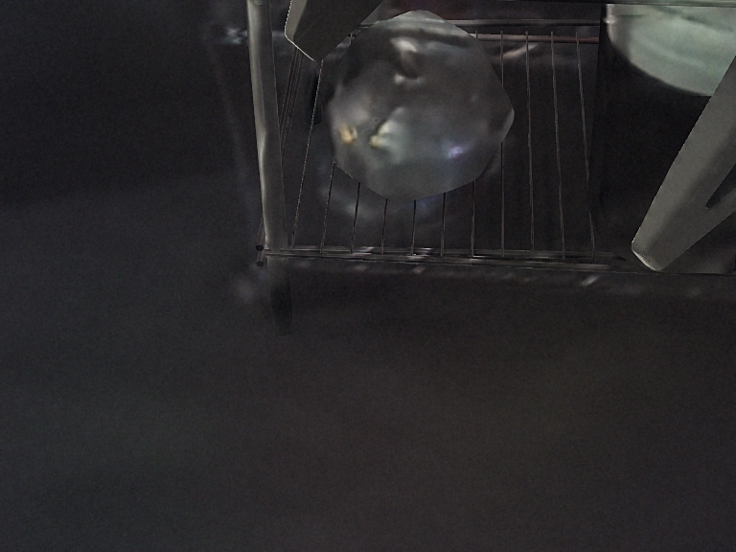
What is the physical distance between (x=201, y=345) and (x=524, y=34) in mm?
723

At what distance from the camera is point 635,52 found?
51.03 inches

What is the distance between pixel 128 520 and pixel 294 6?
3.663 ft

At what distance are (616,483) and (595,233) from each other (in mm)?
376

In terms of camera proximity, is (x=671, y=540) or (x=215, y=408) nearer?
(x=671, y=540)

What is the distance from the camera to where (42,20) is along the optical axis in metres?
2.048

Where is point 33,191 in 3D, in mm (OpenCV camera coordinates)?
(-404, -102, 1753)

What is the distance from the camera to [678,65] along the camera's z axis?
1.273 metres

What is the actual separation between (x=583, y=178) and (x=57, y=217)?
2.060 feet

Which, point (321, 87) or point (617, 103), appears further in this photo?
point (321, 87)

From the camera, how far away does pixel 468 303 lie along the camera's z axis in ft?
5.206

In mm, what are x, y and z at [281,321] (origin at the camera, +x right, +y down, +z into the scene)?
(-92, 48, 1539)

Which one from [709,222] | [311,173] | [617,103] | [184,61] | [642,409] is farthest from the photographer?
[184,61]

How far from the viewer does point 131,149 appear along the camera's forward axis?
1814 mm

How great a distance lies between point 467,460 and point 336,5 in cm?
112.9

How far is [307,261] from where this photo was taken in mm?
1646

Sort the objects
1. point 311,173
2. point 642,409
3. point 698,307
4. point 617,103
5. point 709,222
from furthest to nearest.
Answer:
1. point 311,173
2. point 698,307
3. point 642,409
4. point 617,103
5. point 709,222

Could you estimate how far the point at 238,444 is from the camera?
56.64 inches

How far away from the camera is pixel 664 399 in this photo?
1.473 metres

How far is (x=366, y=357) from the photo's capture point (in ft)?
5.008

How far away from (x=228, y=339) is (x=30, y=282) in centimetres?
25.0

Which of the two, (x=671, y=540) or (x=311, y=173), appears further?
(x=311, y=173)

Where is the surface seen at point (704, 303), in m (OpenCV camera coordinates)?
(0.366, 0.030, 1.579)
